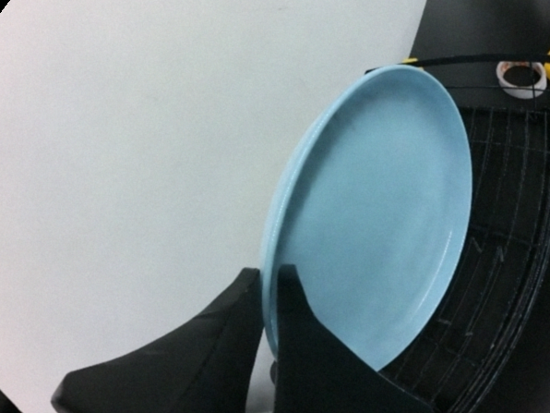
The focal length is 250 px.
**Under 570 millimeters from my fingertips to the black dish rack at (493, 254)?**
Yes

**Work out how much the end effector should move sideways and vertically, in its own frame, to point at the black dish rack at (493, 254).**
Right: 248 millimeters / down: 62 millimeters

